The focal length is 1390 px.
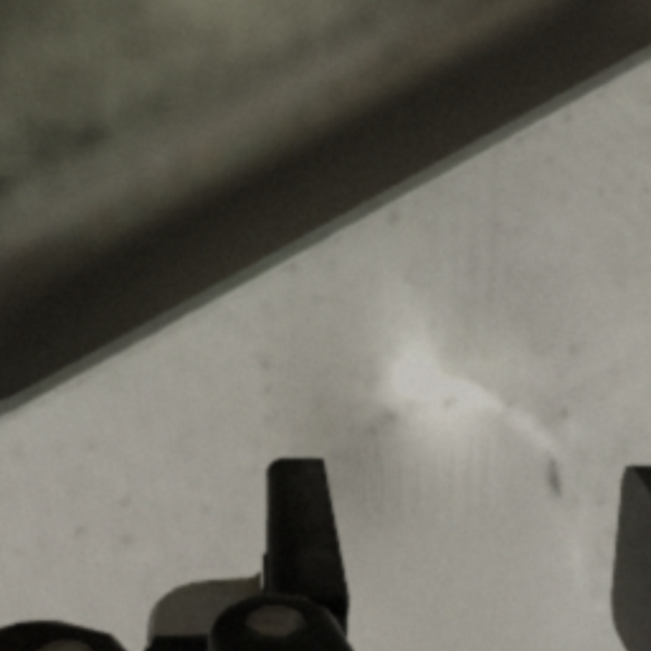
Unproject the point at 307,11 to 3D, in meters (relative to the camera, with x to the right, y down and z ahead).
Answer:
(-0.006, -0.108, 0.473)

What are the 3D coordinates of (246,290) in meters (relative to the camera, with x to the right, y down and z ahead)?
(-0.019, -0.009, 0.332)

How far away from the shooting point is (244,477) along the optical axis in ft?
1.128

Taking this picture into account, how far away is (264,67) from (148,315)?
0.135 meters

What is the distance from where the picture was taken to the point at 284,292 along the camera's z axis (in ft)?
1.097

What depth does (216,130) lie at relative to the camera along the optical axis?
470mm

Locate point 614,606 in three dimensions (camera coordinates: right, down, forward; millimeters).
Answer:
(36, 35, 176)

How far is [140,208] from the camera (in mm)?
461

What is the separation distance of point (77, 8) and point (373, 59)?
0.333 feet

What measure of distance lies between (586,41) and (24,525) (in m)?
0.213

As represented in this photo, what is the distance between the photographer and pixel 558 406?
35.8cm

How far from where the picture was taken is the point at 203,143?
46.9 centimetres

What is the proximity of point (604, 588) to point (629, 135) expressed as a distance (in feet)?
0.396

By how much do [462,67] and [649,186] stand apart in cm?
11.8

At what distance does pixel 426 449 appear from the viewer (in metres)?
0.353

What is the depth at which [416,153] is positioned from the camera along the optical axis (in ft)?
1.278

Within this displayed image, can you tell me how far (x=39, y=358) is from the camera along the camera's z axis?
1.255 ft

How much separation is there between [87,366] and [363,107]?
169 millimetres
